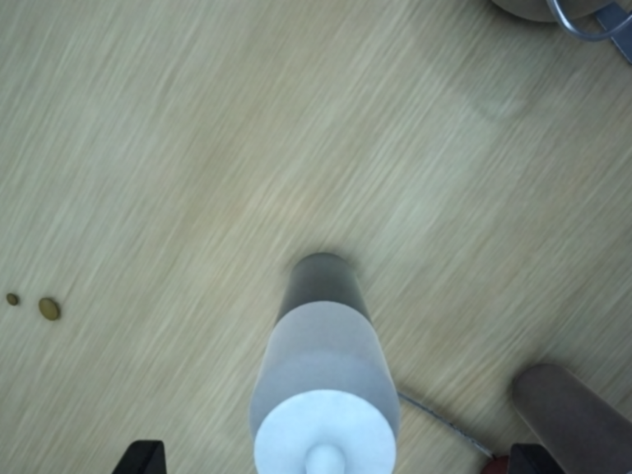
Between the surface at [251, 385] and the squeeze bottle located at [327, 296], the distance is one hundred forty-nine millimetres.
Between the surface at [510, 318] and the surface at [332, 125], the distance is one hundred eighty-four millimetres.
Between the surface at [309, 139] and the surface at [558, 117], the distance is one hundred sixty millimetres.
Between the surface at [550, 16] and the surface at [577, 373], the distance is two hundred forty millimetres.
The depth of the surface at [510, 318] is two hundred fifty millimetres.
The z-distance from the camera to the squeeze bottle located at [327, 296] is one hundred fifty millimetres.
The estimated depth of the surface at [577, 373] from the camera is two hundred fifty-nine millimetres.
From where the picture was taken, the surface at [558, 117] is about two hundred twenty-four millimetres away.
